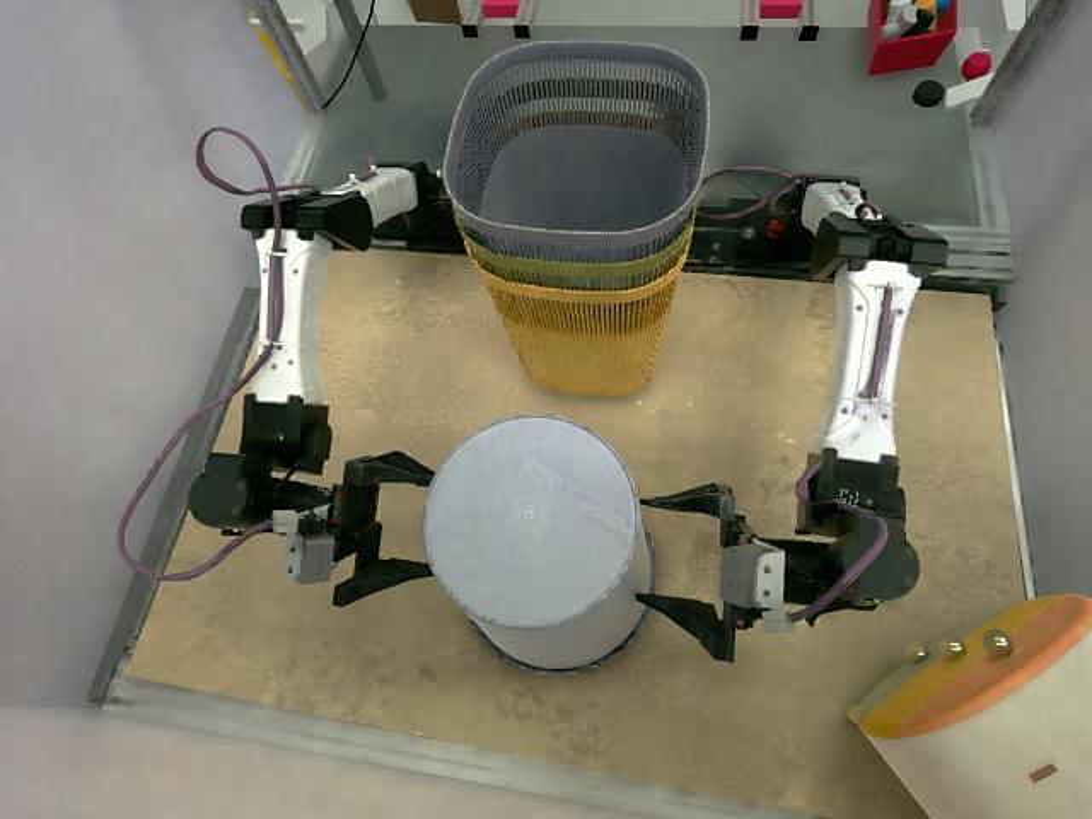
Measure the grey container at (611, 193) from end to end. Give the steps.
Physical size: about 25.4 cm
Endpoints: (447, 143), (706, 158)
Size in pixels = sqrt((706 - 447)^2 + (158 - 143)^2) = 259 px
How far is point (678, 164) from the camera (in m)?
0.737
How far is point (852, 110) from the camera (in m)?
1.089
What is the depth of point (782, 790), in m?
0.710
